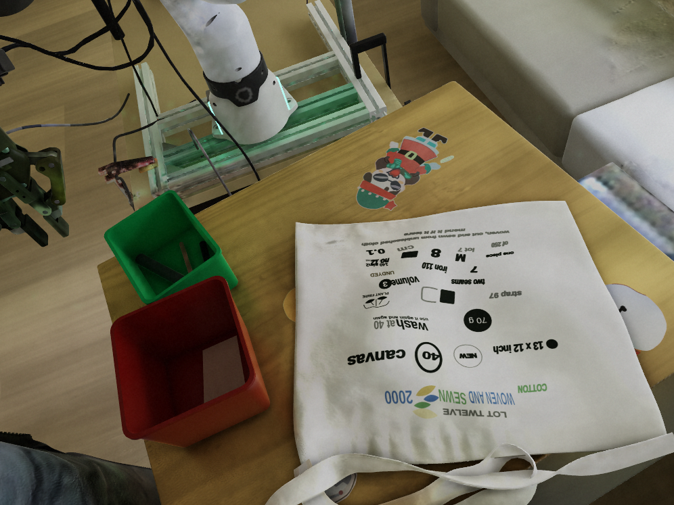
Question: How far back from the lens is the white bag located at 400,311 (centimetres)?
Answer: The white bag located at 400,311 sits about 56.6 cm away.

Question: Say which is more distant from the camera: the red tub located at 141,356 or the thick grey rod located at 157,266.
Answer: I'd go with the thick grey rod.

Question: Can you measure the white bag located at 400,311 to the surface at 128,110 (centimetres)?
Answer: 99.4 cm

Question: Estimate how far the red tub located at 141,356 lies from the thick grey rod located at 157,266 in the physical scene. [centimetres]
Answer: My estimate is 14.7 cm.

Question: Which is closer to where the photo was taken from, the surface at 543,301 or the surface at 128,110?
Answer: The surface at 543,301 is the nearer one.

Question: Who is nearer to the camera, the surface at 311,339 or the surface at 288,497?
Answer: Looks like the surface at 288,497.

